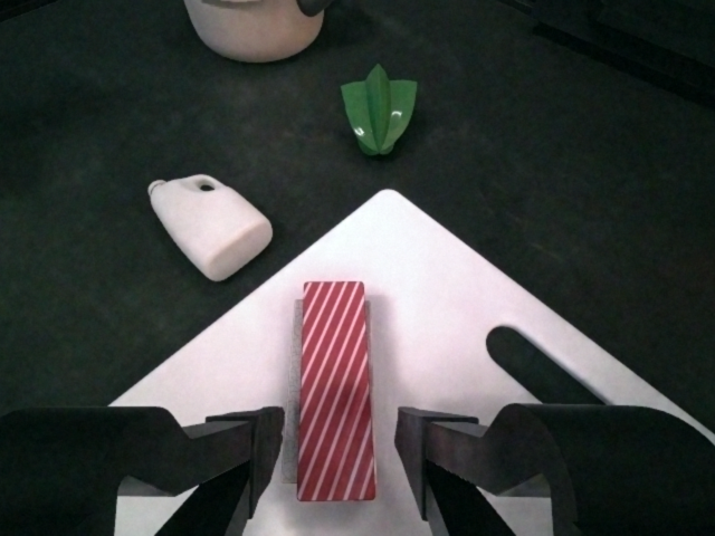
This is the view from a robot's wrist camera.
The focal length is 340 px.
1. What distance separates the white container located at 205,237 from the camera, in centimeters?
Looks like 15.6 cm.
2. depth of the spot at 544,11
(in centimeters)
The depth is 28.0 cm.
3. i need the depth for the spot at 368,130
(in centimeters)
I'd say 20.4 cm.
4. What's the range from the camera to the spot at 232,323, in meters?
The camera is 0.160 m from the spot at 232,323.
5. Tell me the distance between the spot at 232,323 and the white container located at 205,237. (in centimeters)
About 4.3 cm, straight-line.
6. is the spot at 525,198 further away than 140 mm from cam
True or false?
true
